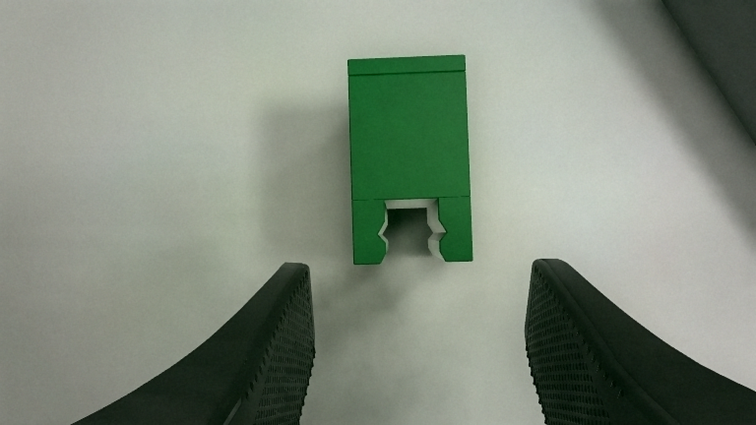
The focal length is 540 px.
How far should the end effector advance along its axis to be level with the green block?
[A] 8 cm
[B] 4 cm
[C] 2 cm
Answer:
C
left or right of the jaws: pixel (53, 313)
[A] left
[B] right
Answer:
A
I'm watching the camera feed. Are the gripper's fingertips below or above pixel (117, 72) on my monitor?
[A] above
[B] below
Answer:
B
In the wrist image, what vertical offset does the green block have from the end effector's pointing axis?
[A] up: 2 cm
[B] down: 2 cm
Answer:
A
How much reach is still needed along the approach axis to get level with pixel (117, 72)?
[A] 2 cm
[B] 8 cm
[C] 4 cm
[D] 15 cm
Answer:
B
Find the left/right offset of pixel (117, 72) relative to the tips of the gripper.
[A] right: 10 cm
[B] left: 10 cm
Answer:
B
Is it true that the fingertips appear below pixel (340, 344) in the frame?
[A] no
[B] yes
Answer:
A
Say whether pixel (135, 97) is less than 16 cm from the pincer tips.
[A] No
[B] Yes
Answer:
B
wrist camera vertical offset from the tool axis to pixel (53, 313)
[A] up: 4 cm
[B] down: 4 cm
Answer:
B
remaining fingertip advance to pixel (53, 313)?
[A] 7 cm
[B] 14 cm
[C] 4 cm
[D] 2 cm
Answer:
C
